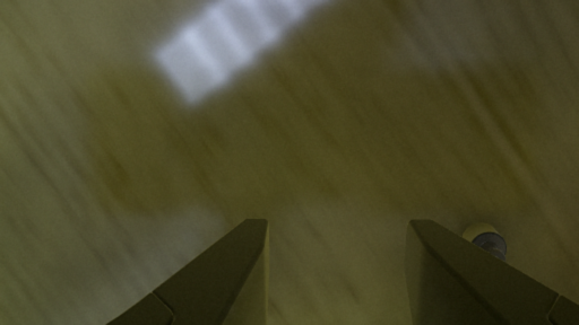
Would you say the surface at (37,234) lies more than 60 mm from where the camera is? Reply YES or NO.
YES
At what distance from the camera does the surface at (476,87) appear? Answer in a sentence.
From the viewpoint of this photo, the surface at (476,87) is 142 mm away.
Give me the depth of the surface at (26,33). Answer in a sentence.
The depth of the surface at (26,33) is 140 mm.
